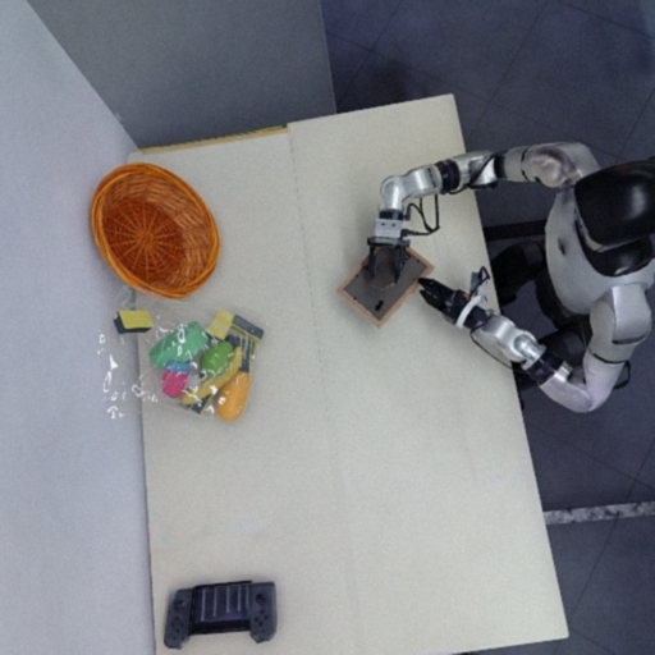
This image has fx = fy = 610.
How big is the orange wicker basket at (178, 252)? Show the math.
Real span ≈ 29.7 cm
Edge pixels: (103, 179), (205, 281)
Span in pixels = √((205 - 103)² + (281 - 179)²) = 144 px
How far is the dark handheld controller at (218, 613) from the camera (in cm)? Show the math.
Real span ≈ 22.2 cm
Edge pixels: (166, 618), (276, 609)
Span in pixels = √((276 - 166)² + (618 - 609)²) = 110 px
Depth = focal length × real span / span in pixels = 610 × 22.2 / 110 = 123.1 cm
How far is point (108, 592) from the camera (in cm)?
109.9
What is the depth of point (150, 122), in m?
1.576
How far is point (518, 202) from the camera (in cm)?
219.1
